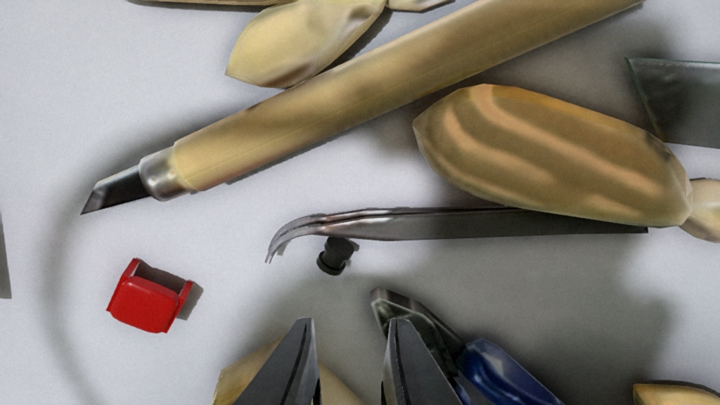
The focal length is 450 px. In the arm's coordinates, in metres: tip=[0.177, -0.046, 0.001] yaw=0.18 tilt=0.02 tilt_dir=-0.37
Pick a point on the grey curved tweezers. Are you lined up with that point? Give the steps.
Grey curved tweezers: at (448, 227)
Spot straight below the gripper: (349, 259)
Gap right in the picture ≈ 0.024 m
Gap up in the picture ≈ 0.013 m
Picture right, in the arm's axes = (cos(yaw), sin(yaw)) = (cos(0.18), sin(0.18)) = (0.984, 0.179)
Picture up, in the arm's axes = (-sin(yaw), cos(yaw)) = (-0.179, 0.984)
Move = gap right * picture right + gap up * picture up = 0.024 * (0.984, 0.179) + 0.013 * (-0.179, 0.984) = (0.021, 0.017) m
Goal = tip + move = (0.177, -0.046) + (0.021, 0.017) = (0.198, -0.029) m
Length of the move = sqrt(0.021^2 + 0.017^2) = 0.027 m
Lined up (within 0.02 m)? 0.027 >= 0.02, so no
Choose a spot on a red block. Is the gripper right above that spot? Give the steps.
Red block: at (138, 296)
Spot straight below the gripper: (349, 259)
Gap right in the picture ≈ -0.054 m
Gap up in the picture ≈ -0.004 m
Picture right, in the arm's axes = (cos(yaw), sin(yaw)) = (cos(0.18), sin(0.18)) = (0.984, 0.179)
Picture up, in the arm's axes = (-sin(yaw), cos(yaw)) = (-0.179, 0.984)
Move = gap right * picture right + gap up * picture up = -0.054 * (0.984, 0.179) + (-0.004) * (-0.179, 0.984) = (-0.052, -0.014) m
Goal = tip + move = (0.177, -0.046) + (-0.052, -0.014) = (0.125, -0.060) m
Length of the move = sqrt((-0.052)^2 + (-0.014)^2) = 0.054 m
Lined up (within 0.02 m)? 0.054 >= 0.02, so no
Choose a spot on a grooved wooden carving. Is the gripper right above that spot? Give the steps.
Grooved wooden carving: at (452, 133)
Spot straight below the gripper: (349, 259)
Gap right in the picture ≈ 0.020 m
Gap up in the picture ≈ 0.041 m
Picture right, in the arm's axes = (cos(yaw), sin(yaw)) = (cos(0.18), sin(0.18)) = (0.984, 0.179)
Picture up, in the arm's axes = (-sin(yaw), cos(yaw)) = (-0.179, 0.984)
Move = gap right * picture right + gap up * picture up = 0.020 * (0.984, 0.179) + 0.041 * (-0.179, 0.984) = (0.012, 0.044) m
Goal = tip + move = (0.177, -0.046) + (0.012, 0.044) = (0.189, -0.002) m
Length of the move = sqrt(0.012^2 + 0.044^2) = 0.046 m
Lined up (within 0.02 m)? 0.046 >= 0.02, so no
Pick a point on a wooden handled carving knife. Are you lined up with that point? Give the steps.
Wooden handled carving knife: at (304, 107)
Spot straight below the gripper: (349, 259)
Gap right in the picture ≈ -0.009 m
Gap up in the picture ≈ 0.045 m
Picture right, in the arm's axes = (cos(yaw), sin(yaw)) = (cos(0.18), sin(0.18)) = (0.984, 0.179)
Picture up, in the arm's axes = (-sin(yaw), cos(yaw)) = (-0.179, 0.984)
Move = gap right * picture right + gap up * picture up = -0.009 * (0.984, 0.179) + 0.045 * (-0.179, 0.984) = (-0.017, 0.043) m
Goal = tip + move = (0.177, -0.046) + (-0.017, 0.043) = (0.160, -0.003) m
Length of the move = sqrt((-0.017)^2 + 0.043^2) = 0.046 m
Lined up (within 0.02 m)? 0.046 >= 0.02, so no
